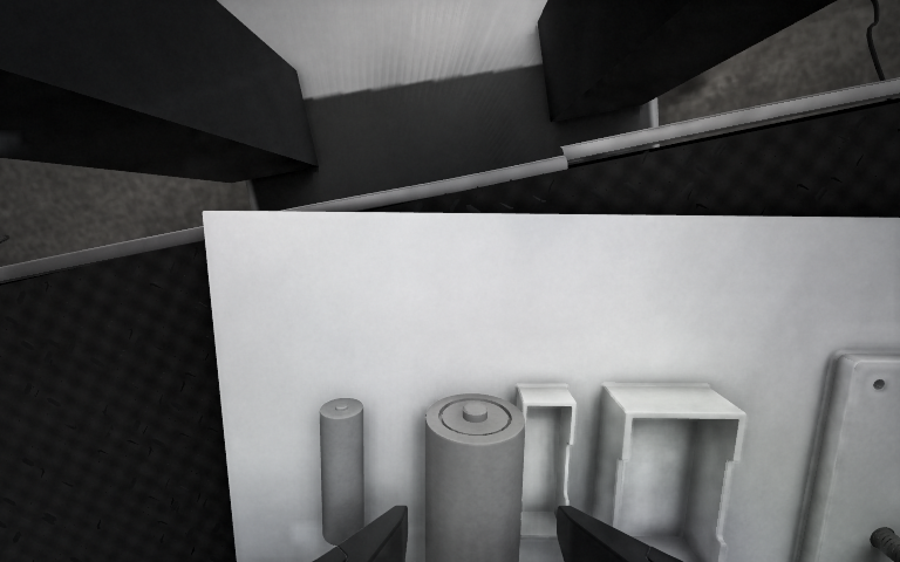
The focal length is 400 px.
Verify: TCP axis passes within 3.3 centimeters of the slim grey cylinder @ (x=348, y=427). (Y/N) -> N
For the fingertips, which is closer: the spot at (x=813, y=276) or the spot at (x=666, y=521)? -> the spot at (x=666, y=521)
In which lateral direction, left or right, does the spot at (x=670, y=61) sit relative to the gripper? -> right
Along the approach direction, how far must the gripper still advance to reach the slim grey cylinder @ (x=348, y=427)? -> 1.2 centimeters
Forward distance along the tool axis, fingertips to the spot at (x=670, y=61)? -> 28.3 centimeters
How big a vertical shift, in the gripper frame, aims the gripper at the spot at (x=670, y=61)? -> up by 26.0 centimeters
